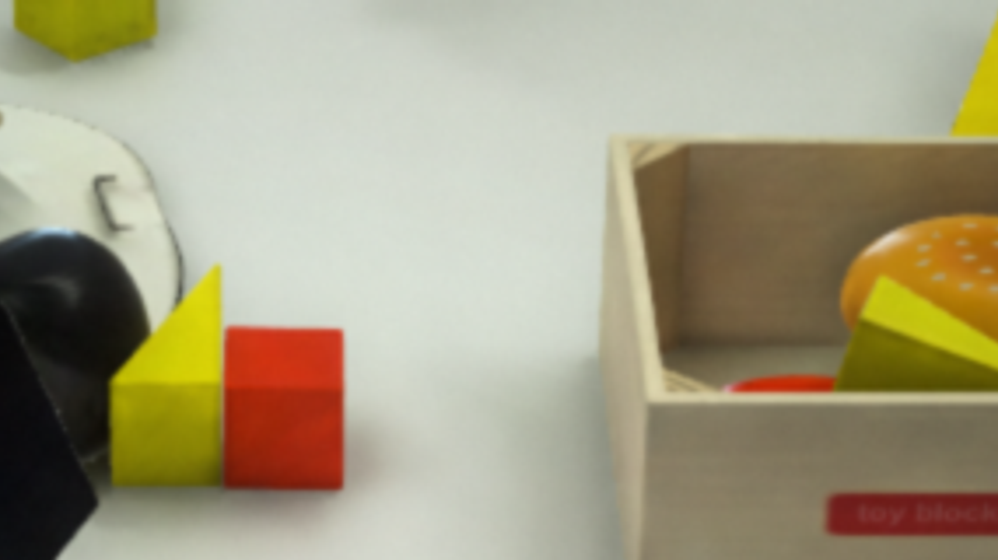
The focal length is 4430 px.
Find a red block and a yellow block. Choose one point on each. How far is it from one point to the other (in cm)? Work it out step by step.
Red block: at (285, 414), depth ≈ 104.7 cm
Yellow block: at (180, 390), depth ≈ 104.4 cm
Offset in the image plane ≈ 2.5 cm
Depth offset = 104.7 - 104.4 = 0.3 cm
Total distance = √(offset in the image plane² + depth offset²) = √(2.5² + 0.3²) = 2.5 cm
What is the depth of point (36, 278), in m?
1.045
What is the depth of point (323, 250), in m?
1.162
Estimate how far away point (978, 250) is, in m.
1.058
